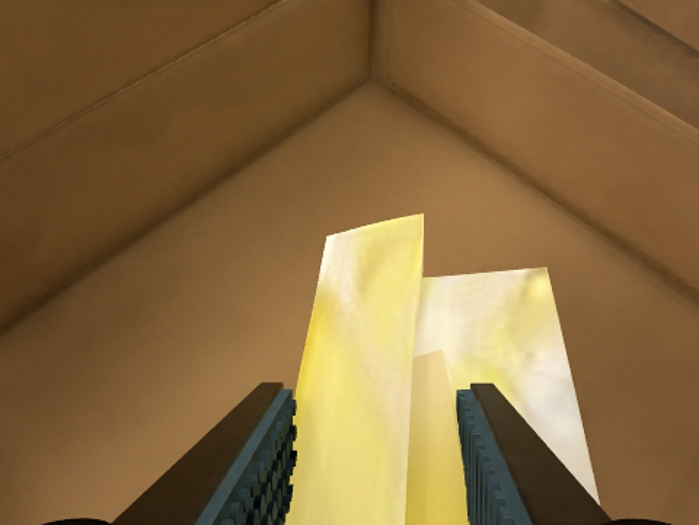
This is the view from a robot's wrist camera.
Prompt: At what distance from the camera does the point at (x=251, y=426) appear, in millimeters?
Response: 94mm

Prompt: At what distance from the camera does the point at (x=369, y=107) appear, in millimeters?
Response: 360mm

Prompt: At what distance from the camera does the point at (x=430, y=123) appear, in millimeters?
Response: 352mm

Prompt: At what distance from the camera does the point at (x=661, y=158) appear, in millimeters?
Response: 249mm

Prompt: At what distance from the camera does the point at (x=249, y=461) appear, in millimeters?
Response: 83mm

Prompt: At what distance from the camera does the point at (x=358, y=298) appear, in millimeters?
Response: 135mm

